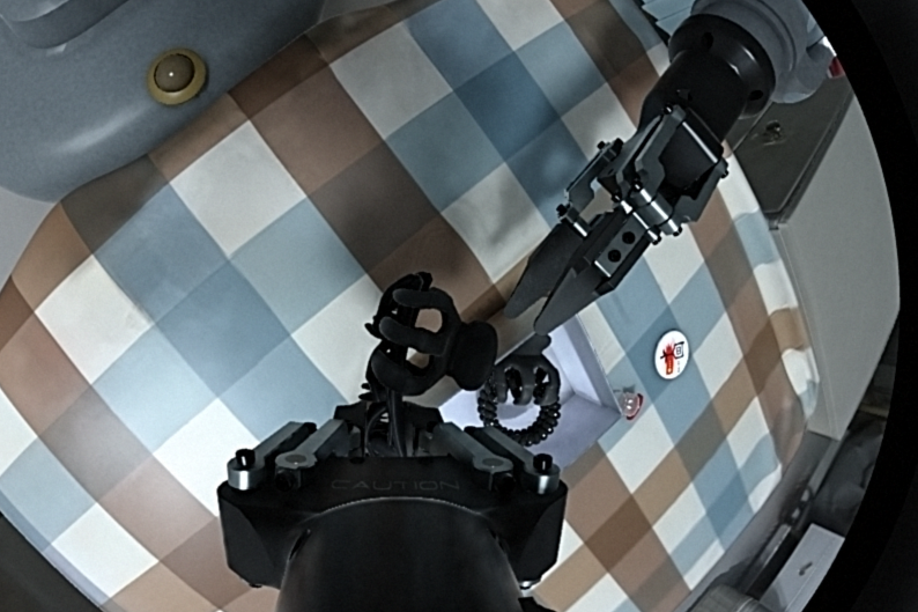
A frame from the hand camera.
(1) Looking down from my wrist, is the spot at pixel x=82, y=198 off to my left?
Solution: Yes.
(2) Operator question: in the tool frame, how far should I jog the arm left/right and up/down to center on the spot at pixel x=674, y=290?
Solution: Right by 26.4 cm; up by 4.6 cm.
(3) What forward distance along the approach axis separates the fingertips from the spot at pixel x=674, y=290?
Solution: ~15.2 cm.
